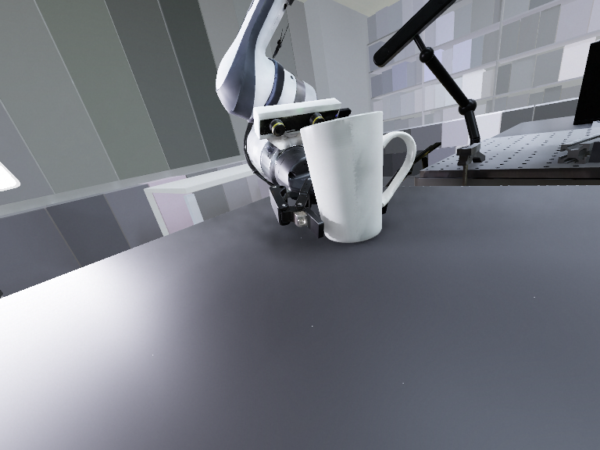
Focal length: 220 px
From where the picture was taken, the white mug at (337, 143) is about 20.4 centimeters away.
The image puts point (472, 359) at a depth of 10.9 centimeters.
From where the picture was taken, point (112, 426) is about 11.2 centimeters away.
